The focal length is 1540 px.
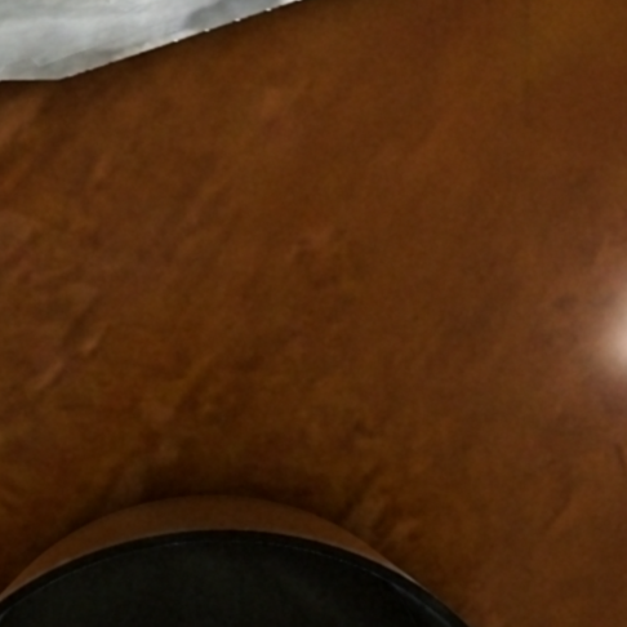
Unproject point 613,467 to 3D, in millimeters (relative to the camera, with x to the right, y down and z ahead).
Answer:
(45, 23, 238)

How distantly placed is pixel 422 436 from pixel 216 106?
0.06 m

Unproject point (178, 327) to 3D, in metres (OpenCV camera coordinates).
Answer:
(-0.020, 0.002, 0.228)

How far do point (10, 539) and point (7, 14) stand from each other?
0.09 meters

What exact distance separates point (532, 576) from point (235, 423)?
52 millimetres

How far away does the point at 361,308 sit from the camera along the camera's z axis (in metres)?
0.23

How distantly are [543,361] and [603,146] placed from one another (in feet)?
0.11

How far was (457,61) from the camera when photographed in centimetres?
22.5

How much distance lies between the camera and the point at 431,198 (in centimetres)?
22.8

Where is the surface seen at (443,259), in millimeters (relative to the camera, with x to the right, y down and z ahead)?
(19, -8, 230)

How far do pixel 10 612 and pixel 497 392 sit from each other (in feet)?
0.27

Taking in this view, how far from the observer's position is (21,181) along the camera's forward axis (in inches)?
8.73

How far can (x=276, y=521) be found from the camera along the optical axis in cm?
20.8

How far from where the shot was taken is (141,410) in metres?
0.23

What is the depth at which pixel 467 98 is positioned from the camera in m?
0.23

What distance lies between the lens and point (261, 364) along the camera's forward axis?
230mm

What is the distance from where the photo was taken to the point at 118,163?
0.22 m
